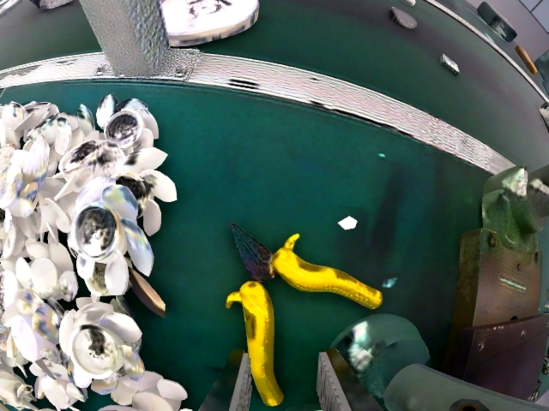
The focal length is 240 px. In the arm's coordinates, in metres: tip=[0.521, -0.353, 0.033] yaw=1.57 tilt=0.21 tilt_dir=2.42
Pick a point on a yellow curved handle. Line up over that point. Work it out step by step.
Yellow curved handle: at (324, 278)
Where the gripper would land: (272, 346)
Offset right in the image ≈ 0.028 m
Offset up in the image ≈ 0.042 m
Image right, in the arm's axes = (cos(yaw), sin(yaw)) = (cos(1.57), sin(1.57)) = (0.001, 1.000)
Image up, in the arm's axes = (-sin(yaw), cos(yaw)) = (-1.000, 0.001)
Move = offset right * image right + offset up * image up = 0.028 * (0.001, 1.000) + 0.042 * (-1.000, 0.001) = (-0.042, 0.028) m
Goal = tip + move = (0.521, -0.353) + (-0.042, 0.028) = (0.479, -0.325) m
Length of the move = sqrt((-0.042)^2 + 0.028^2) = 0.050 m
Lined up already (within 0.02 m)? 0.050 >= 0.02, so no
